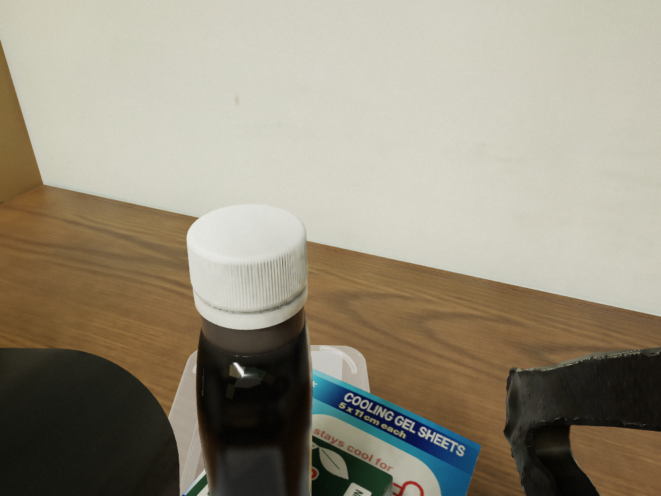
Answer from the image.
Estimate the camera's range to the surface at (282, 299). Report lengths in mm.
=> 124mm
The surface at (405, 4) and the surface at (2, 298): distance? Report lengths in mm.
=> 501mm
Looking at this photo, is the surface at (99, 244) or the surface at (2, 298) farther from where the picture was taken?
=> the surface at (99, 244)
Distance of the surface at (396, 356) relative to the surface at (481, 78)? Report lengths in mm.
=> 273mm
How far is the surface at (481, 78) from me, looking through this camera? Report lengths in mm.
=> 487mm
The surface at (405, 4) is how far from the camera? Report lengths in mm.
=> 480mm
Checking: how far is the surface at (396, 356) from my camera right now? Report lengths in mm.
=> 475mm
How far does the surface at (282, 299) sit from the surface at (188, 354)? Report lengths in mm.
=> 377mm
